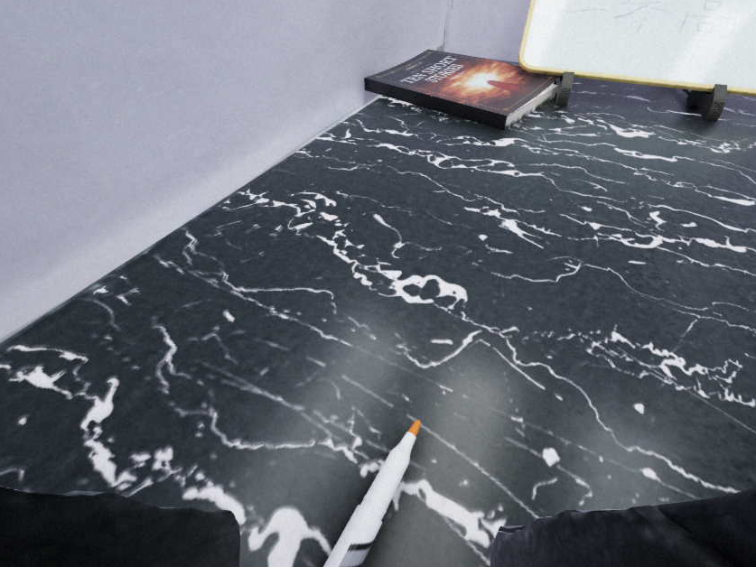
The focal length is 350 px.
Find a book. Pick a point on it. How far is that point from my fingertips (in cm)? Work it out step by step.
Where the fingertips would meet: at (361, 505), depth: about 6.5 cm
Book: at (414, 78), depth: about 44.7 cm
Ahead = object depth - fingertip depth = 44.7 - 6.5 = 38.2 cm
Right of the fingertips: about 2.2 cm
Down from the fingertips: about -28.7 cm
Total distance = sqrt(ahead^2 + right^2 + down^2) = sqrt(38.2^2 + 2.2^2 + (-28.7)^2) = 47.8 cm
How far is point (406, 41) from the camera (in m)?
0.534
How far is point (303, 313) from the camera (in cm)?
18.6
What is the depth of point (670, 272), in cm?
21.1
